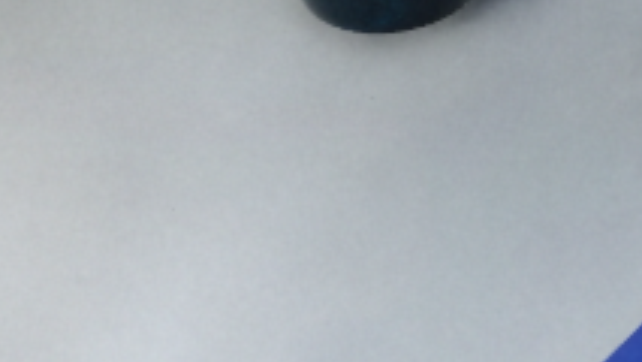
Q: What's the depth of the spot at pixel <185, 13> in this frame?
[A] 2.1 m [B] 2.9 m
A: [A] 2.1 m
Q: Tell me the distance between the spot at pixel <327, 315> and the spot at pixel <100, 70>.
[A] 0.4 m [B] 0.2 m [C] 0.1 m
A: [B] 0.2 m
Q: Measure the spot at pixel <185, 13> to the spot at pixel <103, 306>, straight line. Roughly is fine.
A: 0.2 m.
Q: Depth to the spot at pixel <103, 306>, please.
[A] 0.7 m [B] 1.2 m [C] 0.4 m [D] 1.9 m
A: [D] 1.9 m
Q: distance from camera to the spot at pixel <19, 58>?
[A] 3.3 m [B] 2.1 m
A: [B] 2.1 m
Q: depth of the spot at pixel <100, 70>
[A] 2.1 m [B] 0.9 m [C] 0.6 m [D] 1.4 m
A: [A] 2.1 m
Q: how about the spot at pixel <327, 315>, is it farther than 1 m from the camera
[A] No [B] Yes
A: [B] Yes
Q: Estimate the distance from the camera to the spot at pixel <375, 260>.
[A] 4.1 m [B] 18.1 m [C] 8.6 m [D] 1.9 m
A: [D] 1.9 m
